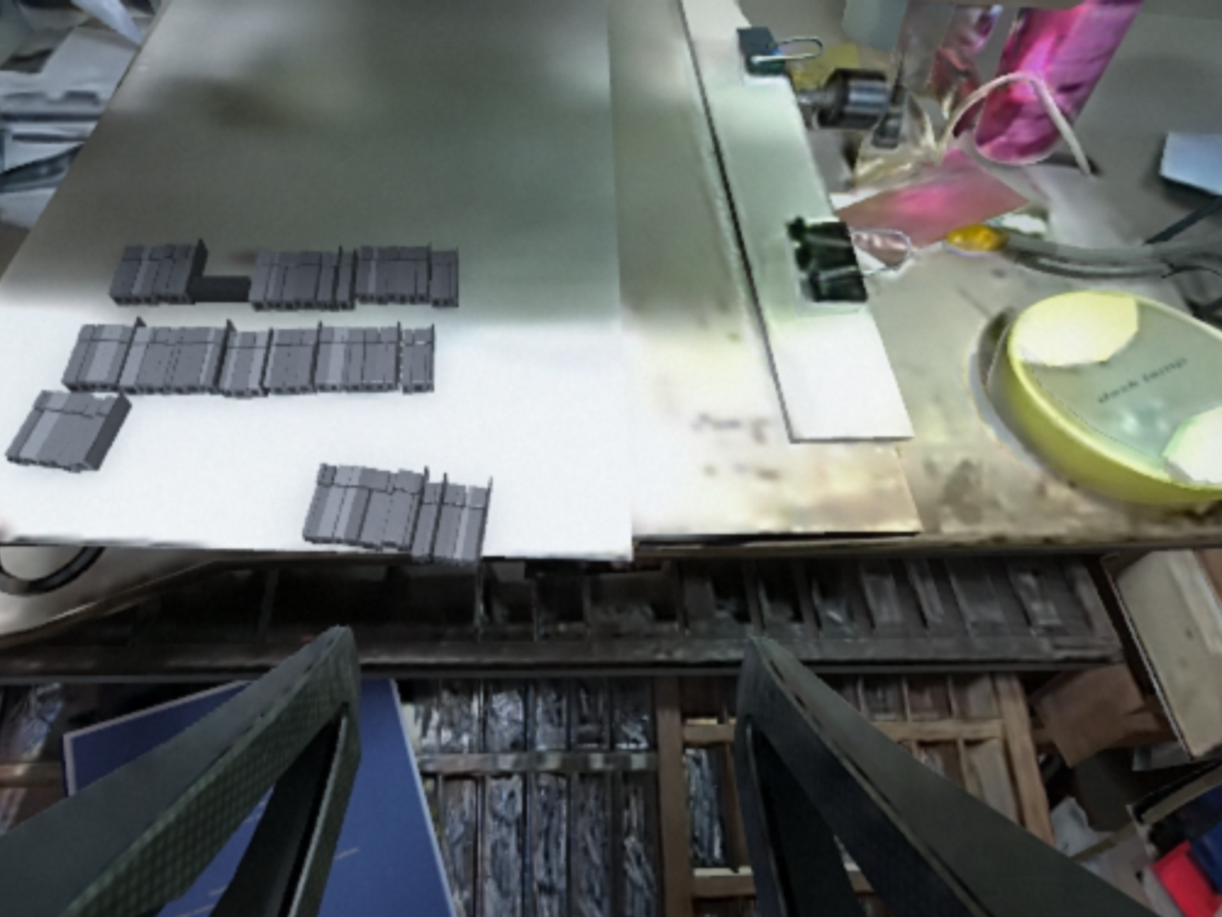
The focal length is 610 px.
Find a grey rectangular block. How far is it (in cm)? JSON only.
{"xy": [93, 459], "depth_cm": 17.1}
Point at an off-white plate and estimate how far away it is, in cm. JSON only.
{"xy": [674, 388], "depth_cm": 20.8}
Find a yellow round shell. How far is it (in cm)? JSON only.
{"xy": [1123, 437], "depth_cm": 30.4}
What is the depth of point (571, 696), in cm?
46.6
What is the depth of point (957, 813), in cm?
5.9
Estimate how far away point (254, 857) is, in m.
0.084
